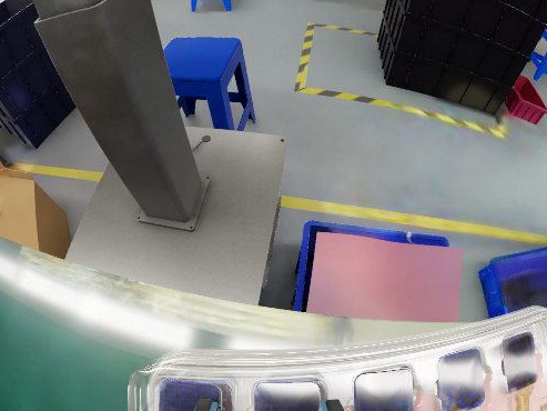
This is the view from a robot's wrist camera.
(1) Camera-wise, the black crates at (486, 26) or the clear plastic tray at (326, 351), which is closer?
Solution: The closer one is the clear plastic tray.
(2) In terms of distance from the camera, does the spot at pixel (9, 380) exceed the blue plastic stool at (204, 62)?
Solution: no
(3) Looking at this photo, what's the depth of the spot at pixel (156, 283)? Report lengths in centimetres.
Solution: It's about 68.8cm away.
